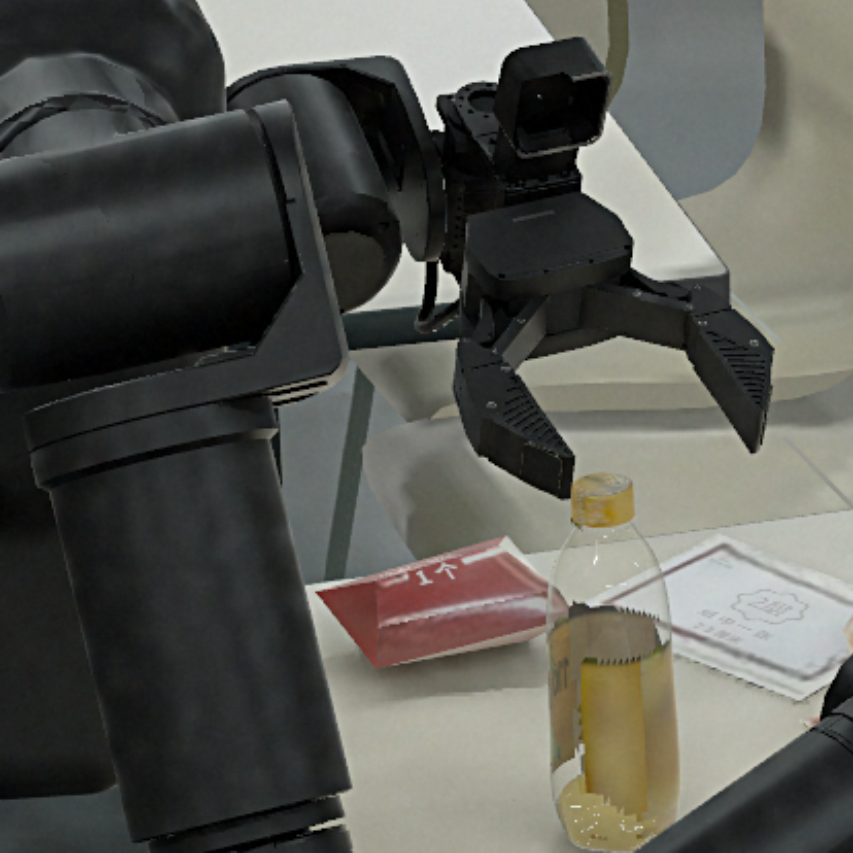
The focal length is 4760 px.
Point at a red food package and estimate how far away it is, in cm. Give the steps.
Position in the image: (476, 594)
Endpoints: (423, 560), (451, 655)
Size in the image = sqrt((451 - 423)^2 + (655 - 560)^2) = 99 px
True size: about 5.5 cm
Depth = focal length * true size / size in the image = 4760 * 5.5 / 99 = 264.4 cm
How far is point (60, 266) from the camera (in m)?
1.748
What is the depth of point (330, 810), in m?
1.766
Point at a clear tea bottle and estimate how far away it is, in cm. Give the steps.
Position in the image: (600, 683)
Endpoints: (548, 688), (673, 680)
Size in the image = sqrt((673 - 548)^2 + (688 - 680)^2) = 125 px
True size: about 6.1 cm
Depth = focal length * true size / size in the image = 4760 * 6.1 / 125 = 232.3 cm
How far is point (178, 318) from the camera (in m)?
1.768
